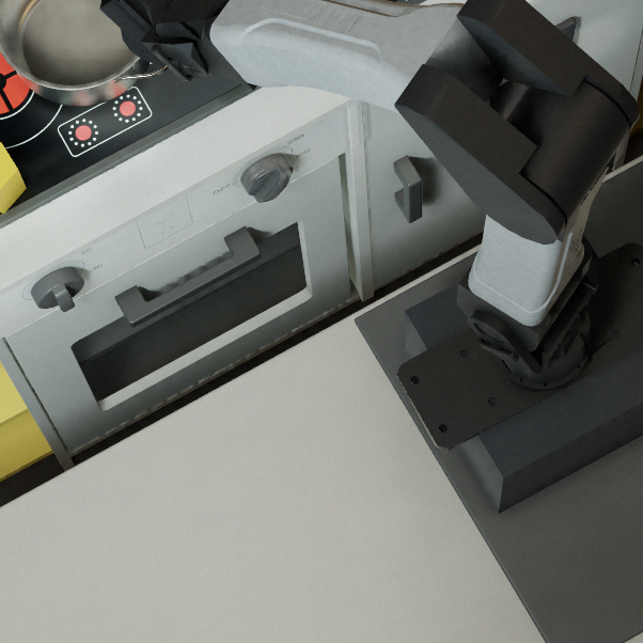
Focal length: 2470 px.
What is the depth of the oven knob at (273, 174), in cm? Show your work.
Actual size ≈ 4.0 cm
Opposite edges: (246, 192), (290, 163)
Size in pixels = √((290 − 246)² + (192 − 163)²) = 53 px
Depth = focal length × actual size ÷ size in pixels = 2470 × 4.0 ÷ 53 = 186.4 cm
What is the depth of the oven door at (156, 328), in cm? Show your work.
Actual size ≈ 29.6 cm
Opposite edges: (37, 394), (344, 227)
Size in pixels = √((344 − 37)² + (394 − 227)²) = 349 px
Depth = focal length × actual size ÷ size in pixels = 2470 × 29.6 ÷ 349 = 209.5 cm
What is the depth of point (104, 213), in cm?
180.2
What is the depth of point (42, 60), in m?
1.84
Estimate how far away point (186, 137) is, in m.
1.82
